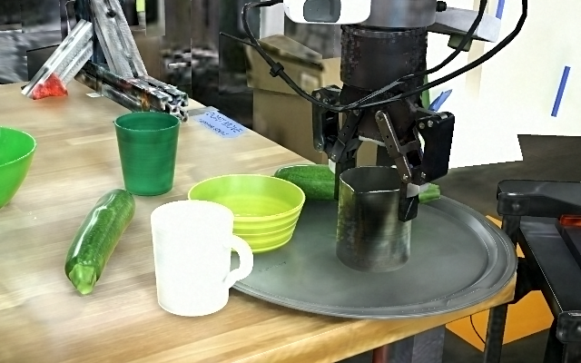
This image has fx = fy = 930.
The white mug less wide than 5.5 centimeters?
No.
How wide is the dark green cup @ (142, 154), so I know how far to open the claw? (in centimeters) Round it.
6 centimeters.
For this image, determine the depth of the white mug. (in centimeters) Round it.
80 centimeters.
